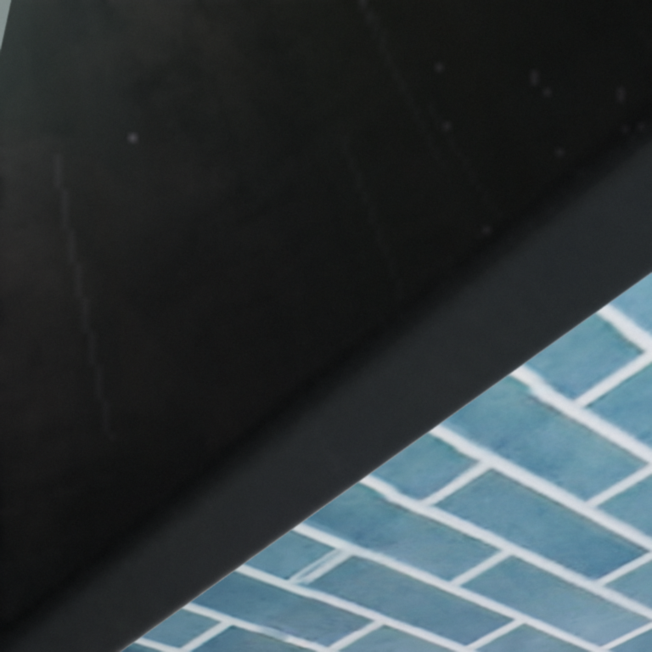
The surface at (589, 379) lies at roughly 0.390 meters from the camera.
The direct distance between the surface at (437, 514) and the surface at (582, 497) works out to 0.063 meters.
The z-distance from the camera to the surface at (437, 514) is 0.449 meters.
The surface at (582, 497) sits 0.450 meters from the camera.
